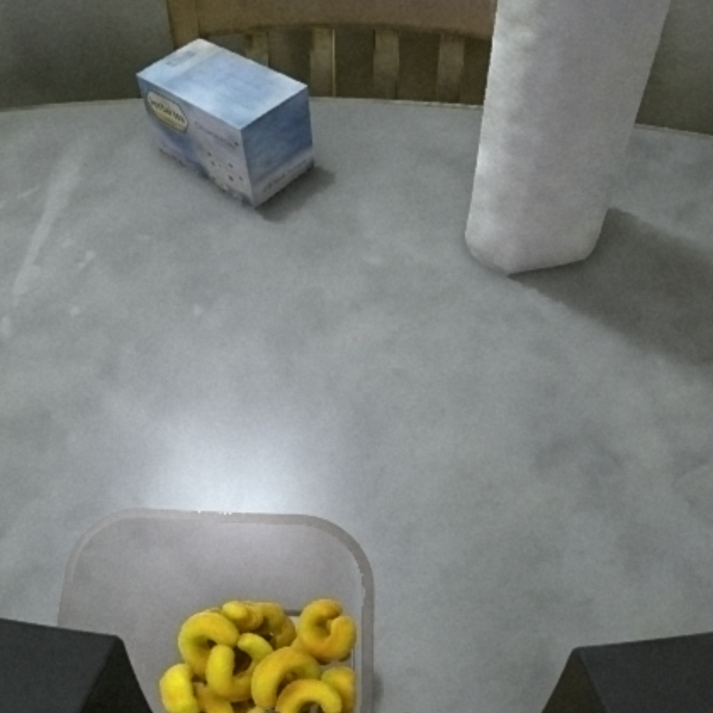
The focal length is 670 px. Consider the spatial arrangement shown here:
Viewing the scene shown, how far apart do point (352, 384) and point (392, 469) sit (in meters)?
0.062

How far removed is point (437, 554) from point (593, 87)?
26.9cm

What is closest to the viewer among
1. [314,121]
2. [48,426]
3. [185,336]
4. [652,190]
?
[48,426]

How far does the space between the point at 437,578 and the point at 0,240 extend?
42.6 centimetres

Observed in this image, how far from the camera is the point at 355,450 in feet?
1.275

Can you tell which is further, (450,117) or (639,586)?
(450,117)

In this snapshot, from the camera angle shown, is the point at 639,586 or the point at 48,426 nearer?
the point at 639,586

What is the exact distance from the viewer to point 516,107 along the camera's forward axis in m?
0.347

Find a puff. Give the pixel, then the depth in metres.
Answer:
(257,645), 0.281 metres

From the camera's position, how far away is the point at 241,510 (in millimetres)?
369

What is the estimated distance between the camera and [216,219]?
0.493m

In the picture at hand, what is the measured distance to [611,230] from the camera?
48.3cm

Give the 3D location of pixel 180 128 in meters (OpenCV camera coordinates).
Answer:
(-0.136, -0.178, 0.487)

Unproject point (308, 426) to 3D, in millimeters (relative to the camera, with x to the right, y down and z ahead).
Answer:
(-29, 42, 398)

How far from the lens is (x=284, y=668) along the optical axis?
26.9 cm

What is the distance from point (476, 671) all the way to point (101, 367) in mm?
299

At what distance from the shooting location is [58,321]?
17.49 inches

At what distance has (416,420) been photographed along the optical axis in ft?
1.309

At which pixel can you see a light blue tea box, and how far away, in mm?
[252, 160], 458 mm
